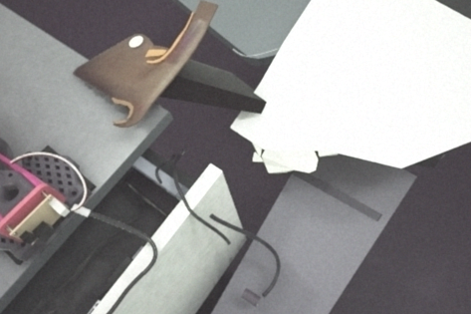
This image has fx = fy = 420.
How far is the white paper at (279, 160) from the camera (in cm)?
54.7
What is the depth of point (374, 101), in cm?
55.7
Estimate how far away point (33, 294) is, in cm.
51.0
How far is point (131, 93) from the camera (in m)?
0.465
